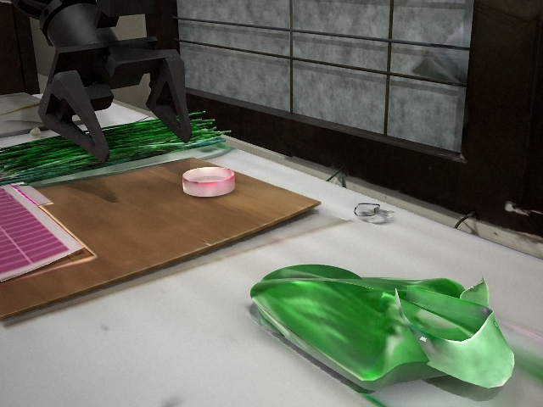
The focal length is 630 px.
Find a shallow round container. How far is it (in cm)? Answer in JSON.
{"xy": [192, 184], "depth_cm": 61.5}
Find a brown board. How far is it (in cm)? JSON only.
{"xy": [137, 217], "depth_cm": 57.4}
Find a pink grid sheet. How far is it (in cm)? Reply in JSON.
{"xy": [22, 186], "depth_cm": 65.7}
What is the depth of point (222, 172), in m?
0.655
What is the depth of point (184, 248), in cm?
51.5
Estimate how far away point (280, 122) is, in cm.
159.2
